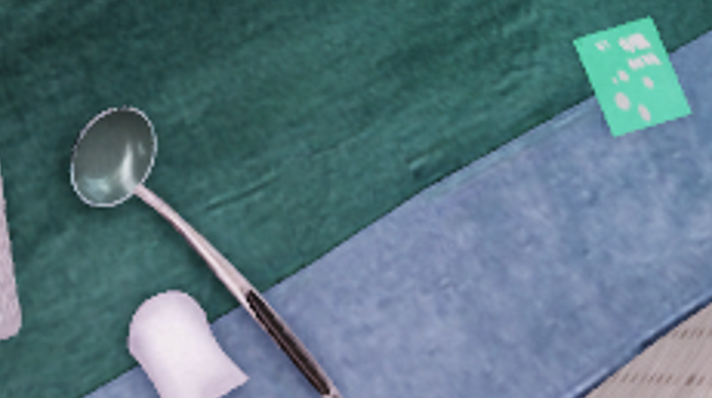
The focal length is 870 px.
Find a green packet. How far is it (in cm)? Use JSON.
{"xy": [633, 97], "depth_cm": 81.8}
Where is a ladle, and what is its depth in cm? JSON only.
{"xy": [103, 152], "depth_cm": 63.5}
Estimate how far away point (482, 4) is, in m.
0.786
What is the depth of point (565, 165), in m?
0.787
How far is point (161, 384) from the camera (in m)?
0.620
